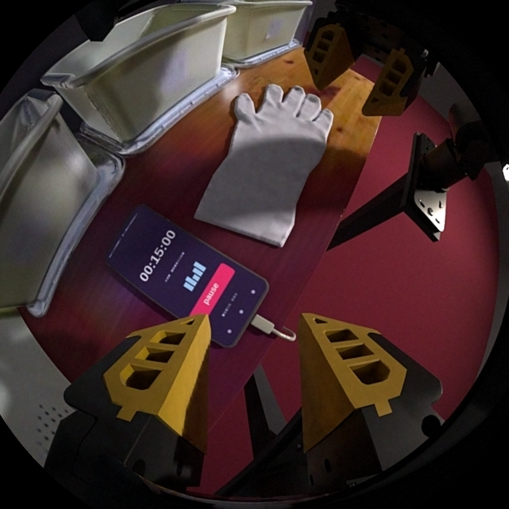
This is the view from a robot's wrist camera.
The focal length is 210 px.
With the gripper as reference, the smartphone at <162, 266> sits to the left.
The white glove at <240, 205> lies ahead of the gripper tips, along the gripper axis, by 133 mm.
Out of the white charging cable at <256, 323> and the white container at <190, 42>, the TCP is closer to the white charging cable.
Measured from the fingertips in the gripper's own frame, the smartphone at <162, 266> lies 85 mm to the left, 23 mm down and 88 mm forward.
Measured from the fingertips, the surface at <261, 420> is 262 mm away.
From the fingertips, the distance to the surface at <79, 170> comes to 220 mm.
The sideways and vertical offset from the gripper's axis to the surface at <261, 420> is 10 mm to the right and 260 mm down.
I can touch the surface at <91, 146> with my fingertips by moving 226 mm to the left, 113 mm up and 180 mm forward.
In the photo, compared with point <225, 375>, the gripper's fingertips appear higher.
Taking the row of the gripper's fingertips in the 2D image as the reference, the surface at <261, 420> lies below it.
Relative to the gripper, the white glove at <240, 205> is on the left.
